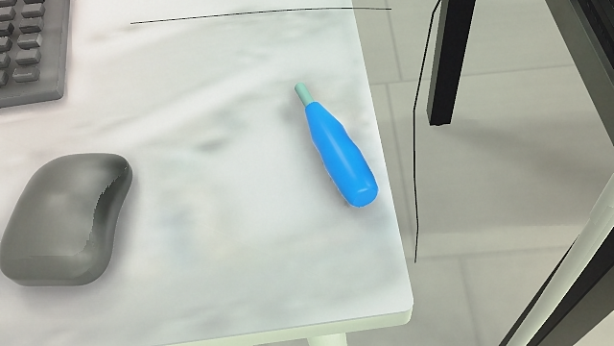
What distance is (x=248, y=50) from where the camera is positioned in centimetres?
41.7

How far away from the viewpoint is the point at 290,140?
0.361 m

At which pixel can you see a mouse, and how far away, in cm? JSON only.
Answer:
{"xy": [42, 249], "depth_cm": 29.4}

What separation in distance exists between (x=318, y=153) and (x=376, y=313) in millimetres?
116

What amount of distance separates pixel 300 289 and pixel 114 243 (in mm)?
124

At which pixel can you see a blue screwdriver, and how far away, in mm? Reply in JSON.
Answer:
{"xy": [347, 163], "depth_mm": 315}

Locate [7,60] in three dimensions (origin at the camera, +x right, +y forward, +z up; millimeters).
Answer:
(-239, 413, 90)

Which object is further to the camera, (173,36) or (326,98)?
(173,36)

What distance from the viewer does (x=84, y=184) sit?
0.316 metres

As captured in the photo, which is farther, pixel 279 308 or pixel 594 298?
pixel 594 298

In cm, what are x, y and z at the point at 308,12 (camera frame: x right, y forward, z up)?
(0.1, 43.5, 13.4)

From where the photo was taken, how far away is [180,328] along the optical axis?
0.294 metres

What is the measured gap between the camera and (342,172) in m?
0.314

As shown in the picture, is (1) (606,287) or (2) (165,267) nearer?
(2) (165,267)

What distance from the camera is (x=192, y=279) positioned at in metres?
0.310

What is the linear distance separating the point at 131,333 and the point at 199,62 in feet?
0.706

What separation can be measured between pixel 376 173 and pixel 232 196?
0.313 feet

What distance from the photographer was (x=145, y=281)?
312 millimetres

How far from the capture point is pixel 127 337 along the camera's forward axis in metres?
0.294
